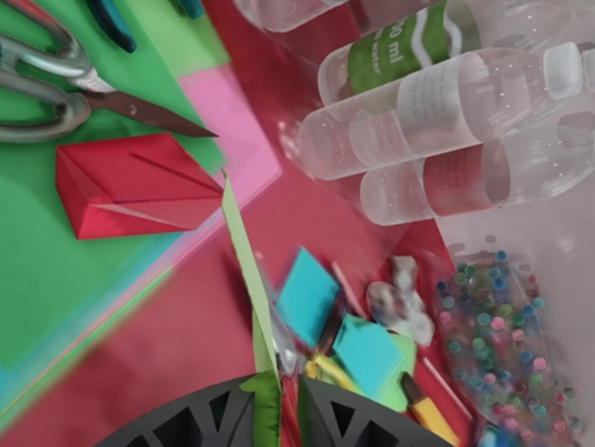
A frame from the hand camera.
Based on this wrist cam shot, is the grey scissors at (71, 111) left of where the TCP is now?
Yep
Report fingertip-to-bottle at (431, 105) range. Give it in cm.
31.0 cm
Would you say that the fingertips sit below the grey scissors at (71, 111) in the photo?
Yep
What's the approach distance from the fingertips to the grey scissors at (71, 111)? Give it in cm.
21.1 cm
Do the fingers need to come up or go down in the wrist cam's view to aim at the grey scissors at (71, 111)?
Up
